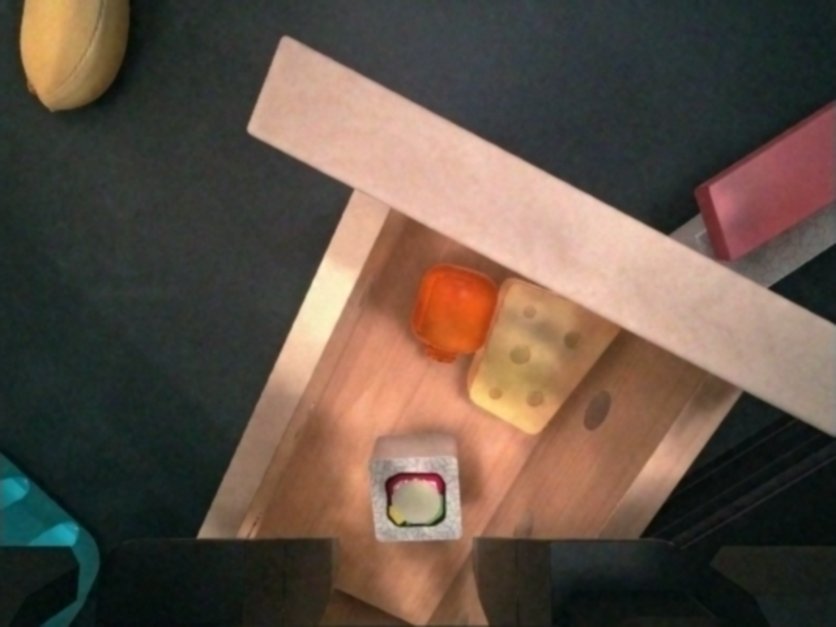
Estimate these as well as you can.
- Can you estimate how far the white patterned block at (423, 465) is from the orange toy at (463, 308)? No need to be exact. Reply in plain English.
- The actual distance between the orange toy at (463, 308) and the white patterned block at (423, 465) is close to 7 cm.
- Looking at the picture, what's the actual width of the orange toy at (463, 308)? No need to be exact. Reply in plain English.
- Side to side, the width of the orange toy at (463, 308) is about 3 cm.
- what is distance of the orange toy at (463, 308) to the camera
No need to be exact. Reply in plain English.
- From where the picture was taken, the orange toy at (463, 308) is about 16 cm away.
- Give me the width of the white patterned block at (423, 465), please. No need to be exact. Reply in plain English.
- The white patterned block at (423, 465) has a width of 4 cm.
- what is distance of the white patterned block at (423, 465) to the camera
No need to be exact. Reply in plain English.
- Along the camera's viewing axis, the white patterned block at (423, 465) is 18 cm out.
